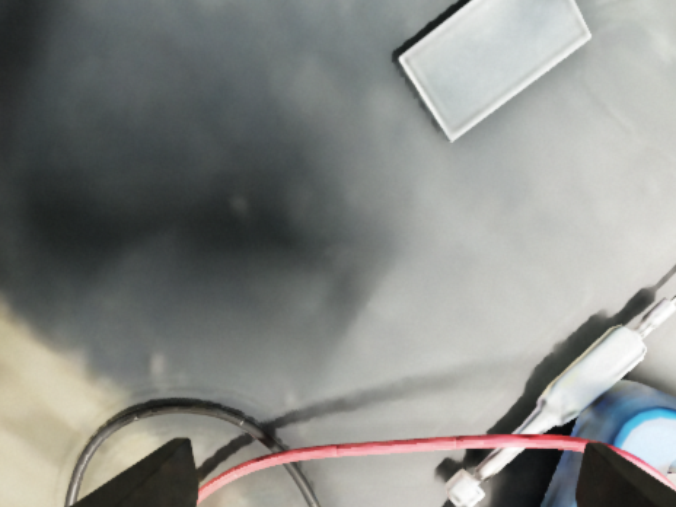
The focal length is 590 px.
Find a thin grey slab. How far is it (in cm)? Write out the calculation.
Location: (459, 75)
Edge pixels: (467, 3), (528, 84)
Size in pixels = sqrt((528 - 467)^2 + (84 - 3)^2) = 101 px
Real size: about 3.0 cm
Distance from the camera = focal length * real size / size in pixels = 590 * 3.0 / 101 = 17.5 cm
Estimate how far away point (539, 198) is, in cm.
18.6
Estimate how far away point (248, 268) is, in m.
0.19
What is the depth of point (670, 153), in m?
0.18
